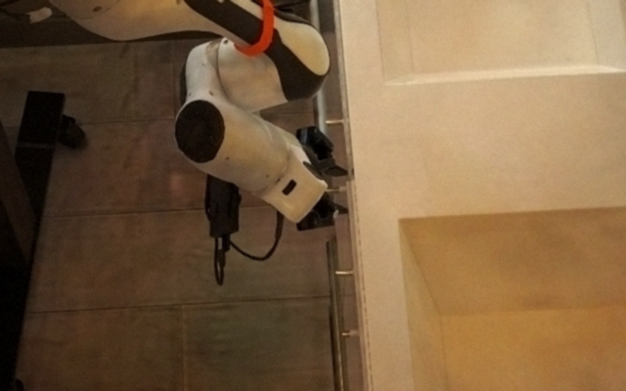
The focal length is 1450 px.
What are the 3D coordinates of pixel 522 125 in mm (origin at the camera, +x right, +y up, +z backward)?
(273, 91, -1888)

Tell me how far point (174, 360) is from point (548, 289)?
0.979m

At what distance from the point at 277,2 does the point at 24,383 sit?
89.3cm

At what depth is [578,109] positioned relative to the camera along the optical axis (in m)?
1.900

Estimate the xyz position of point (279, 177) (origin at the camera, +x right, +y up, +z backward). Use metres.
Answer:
(-0.041, 0.022, -1.767)

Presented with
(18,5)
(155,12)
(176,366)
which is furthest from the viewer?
(18,5)

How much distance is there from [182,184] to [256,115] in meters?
1.084

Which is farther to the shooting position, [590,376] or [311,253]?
[311,253]

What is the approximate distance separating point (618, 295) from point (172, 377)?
102.2 cm

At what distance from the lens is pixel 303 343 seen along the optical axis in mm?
2695

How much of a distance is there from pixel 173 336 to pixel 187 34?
646 millimetres

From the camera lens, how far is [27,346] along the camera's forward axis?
105.75 inches

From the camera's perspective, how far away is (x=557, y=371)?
1877mm

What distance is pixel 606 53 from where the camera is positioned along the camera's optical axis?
2034mm

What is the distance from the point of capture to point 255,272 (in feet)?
9.042

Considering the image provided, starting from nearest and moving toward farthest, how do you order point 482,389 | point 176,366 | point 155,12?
point 155,12, point 482,389, point 176,366

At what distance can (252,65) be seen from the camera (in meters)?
1.693

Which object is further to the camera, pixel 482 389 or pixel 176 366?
pixel 176 366

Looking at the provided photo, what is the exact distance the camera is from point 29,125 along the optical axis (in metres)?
2.739

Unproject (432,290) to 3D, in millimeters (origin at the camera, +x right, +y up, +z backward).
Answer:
(155, -124, -1885)

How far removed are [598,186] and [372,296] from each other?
32.8 centimetres

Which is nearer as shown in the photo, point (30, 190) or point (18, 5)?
point (30, 190)

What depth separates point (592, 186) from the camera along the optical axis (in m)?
1.852
